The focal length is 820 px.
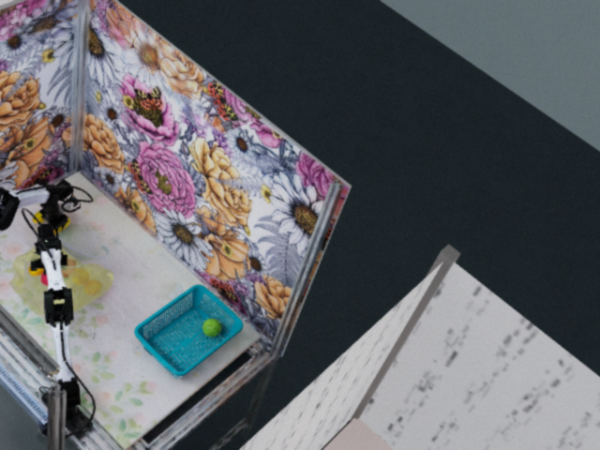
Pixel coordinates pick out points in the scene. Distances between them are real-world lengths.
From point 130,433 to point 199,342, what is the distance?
45.0 cm

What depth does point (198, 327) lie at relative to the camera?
3173 millimetres

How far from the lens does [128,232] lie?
339.8 cm

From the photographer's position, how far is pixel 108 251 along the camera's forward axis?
3.309m

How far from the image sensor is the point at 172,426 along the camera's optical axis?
2.947 meters

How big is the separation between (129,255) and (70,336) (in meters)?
0.443

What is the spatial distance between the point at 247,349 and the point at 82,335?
24.66 inches

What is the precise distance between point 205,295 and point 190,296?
5.8cm

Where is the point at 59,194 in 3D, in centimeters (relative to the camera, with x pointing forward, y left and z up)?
(313.4, 92.3, 11.7)

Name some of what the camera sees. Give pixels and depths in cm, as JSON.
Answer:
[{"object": "blue plastic basket", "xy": [198, 290], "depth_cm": 317.9}]

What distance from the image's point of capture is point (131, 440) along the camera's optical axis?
2822mm

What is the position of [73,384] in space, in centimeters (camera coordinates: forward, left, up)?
(272.6, 75.6, -53.4)

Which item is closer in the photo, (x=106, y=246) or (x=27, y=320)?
(x=27, y=320)

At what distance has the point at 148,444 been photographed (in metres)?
2.847

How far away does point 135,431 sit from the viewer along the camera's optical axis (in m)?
2.845

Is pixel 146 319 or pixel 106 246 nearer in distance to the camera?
pixel 146 319

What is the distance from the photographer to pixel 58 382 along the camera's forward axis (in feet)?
8.896

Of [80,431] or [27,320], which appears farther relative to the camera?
[27,320]
